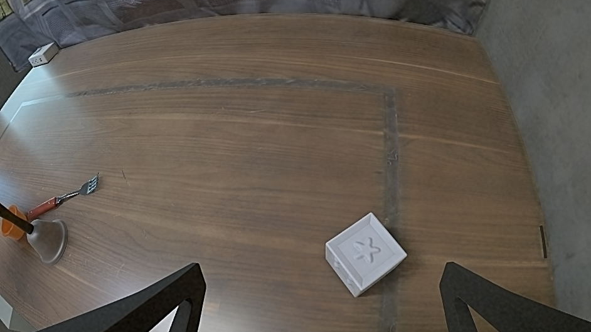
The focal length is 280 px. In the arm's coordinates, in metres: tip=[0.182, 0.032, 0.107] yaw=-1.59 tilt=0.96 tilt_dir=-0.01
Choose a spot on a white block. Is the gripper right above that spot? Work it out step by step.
White block: pixel (360, 244)
Spot straight below the gripper: (324, 311)
Error right in the image: about 0.033 m
Error up in the image: about 0.056 m
Image right, in the arm's axes = (cos(yaw), sin(yaw)) = (cos(-1.59), sin(-1.59)) = (-0.019, -1.000)
Image up, in the arm's axes = (-sin(yaw), cos(yaw)) = (1.000, -0.019)
Move = error right * image right + error up * image up = 0.033 * (-0.019, -1.000) + 0.056 * (1.000, -0.019) = (0.055, -0.034) m
Target = tip + move = (0.182, 0.032) + (0.055, -0.034) = (0.237, -0.002) m
Length of the move = sqrt(0.055^2 + (-0.034)^2) = 0.065 m
Lined up (within 0.02 m)? 0.065 >= 0.02, so no
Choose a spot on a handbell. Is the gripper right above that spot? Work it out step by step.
Handbell: pixel (51, 242)
Spot straight below the gripper: (324, 311)
Error right in the image: about -0.394 m
Error up in the image: about 0.039 m
Image right, in the arm's axes = (cos(yaw), sin(yaw)) = (cos(-1.59), sin(-1.59)) = (-0.019, -1.000)
Image up, in the arm's axes = (-sin(yaw), cos(yaw)) = (1.000, -0.019)
Move = error right * image right + error up * image up = -0.394 * (-0.019, -1.000) + 0.039 * (1.000, -0.019) = (0.046, 0.393) m
Target = tip + move = (0.182, 0.032) + (0.046, 0.393) = (0.228, 0.425) m
Length of the move = sqrt(0.046^2 + 0.393^2) = 0.396 m
Lined up (within 0.02 m)? 0.396 >= 0.02, so no
